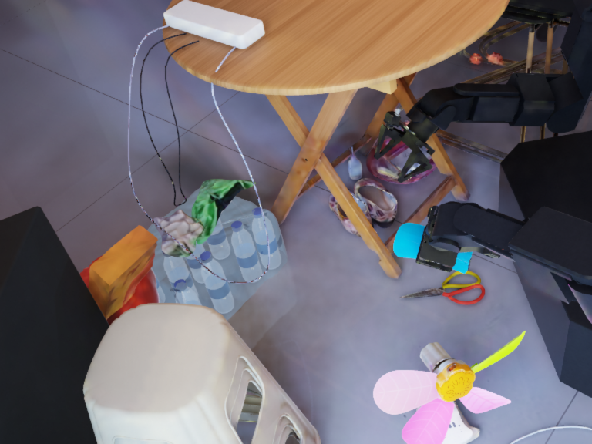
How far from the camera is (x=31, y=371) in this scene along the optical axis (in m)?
1.155

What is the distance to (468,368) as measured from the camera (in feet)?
4.146

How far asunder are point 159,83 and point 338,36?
149.3cm

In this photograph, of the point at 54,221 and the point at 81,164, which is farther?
the point at 81,164

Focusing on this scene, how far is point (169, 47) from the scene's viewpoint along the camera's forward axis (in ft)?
4.654

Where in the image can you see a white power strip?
[182, 18]

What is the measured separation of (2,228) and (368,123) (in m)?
1.346

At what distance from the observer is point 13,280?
1.127 meters

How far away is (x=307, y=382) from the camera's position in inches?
63.11

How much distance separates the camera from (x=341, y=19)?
1.378 meters

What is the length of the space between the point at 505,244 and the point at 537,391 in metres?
0.611

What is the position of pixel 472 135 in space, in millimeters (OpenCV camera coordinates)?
(545, -269, 2139)

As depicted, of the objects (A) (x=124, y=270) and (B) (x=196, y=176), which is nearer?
(A) (x=124, y=270)

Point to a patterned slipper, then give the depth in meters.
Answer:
[385,204], 1.976 meters

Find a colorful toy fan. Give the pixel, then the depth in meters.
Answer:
(428, 423), 1.311 meters

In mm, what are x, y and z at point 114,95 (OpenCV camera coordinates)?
(-703, -491, 2676)

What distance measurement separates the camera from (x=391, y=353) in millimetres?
1621

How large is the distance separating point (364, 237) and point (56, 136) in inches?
53.71

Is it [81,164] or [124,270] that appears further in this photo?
[81,164]

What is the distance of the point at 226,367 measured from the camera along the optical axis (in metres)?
1.040
